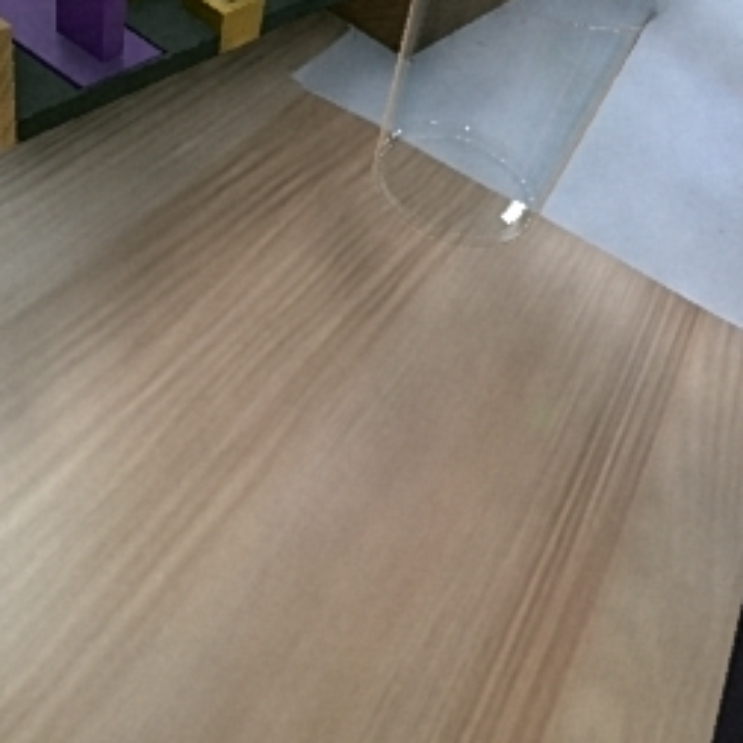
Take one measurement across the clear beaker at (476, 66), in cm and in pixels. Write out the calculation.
Physical size ~ 6.3 cm
Opposite edges: (401, 52), (607, 92)
Apparent size = sqrt((607 - 401)**2 + (92 - 52)**2) = 210 px
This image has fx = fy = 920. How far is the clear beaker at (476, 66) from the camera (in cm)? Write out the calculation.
Distance from the camera = focal length * physical size / apparent size = 920 * 6.3 / 210 = 27.6 cm
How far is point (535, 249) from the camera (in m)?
0.322
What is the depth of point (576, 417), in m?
0.274
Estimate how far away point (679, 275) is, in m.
0.335
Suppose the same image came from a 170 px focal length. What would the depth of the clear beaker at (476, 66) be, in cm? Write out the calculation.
Distance from the camera = focal length * physical size / apparent size = 170 * 6.3 / 210 = 5.1 cm
